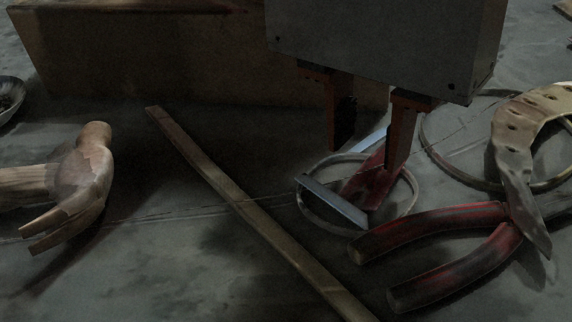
1. As seen in the photo, which lies farther from the camera: the thin ring at 482,183 or the thin wooden stick at 345,297? Tell me briefly.
The more distant is the thin ring.
2. Find the distance between the cutter blade at 327,197 and the camera. [inches] Tell me briefly.
I'd say 16.2 inches.
3. Please tell me the depth of the wooden handled hammer at 77,185 as seen from the camera. [inches] Tell me briefly.
Looks like 14.7 inches.
4. depth from camera for pixel 243,156
[inches] Tell me briefly.
Depth: 18.6 inches.
